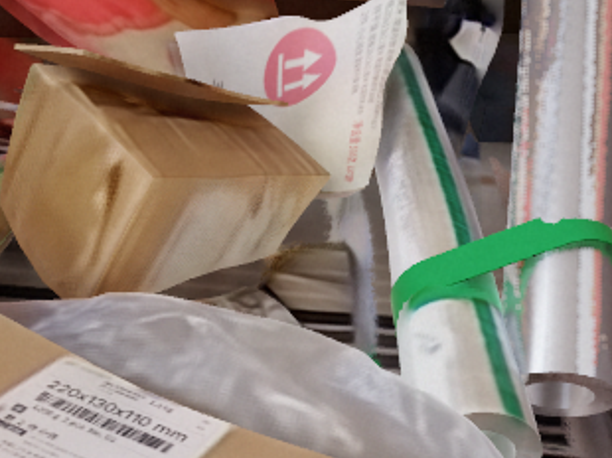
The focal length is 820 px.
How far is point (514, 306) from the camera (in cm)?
43.0
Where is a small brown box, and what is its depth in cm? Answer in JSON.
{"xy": [180, 160], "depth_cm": 41.3}
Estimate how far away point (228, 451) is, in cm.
27.5
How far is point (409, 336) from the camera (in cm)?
43.3
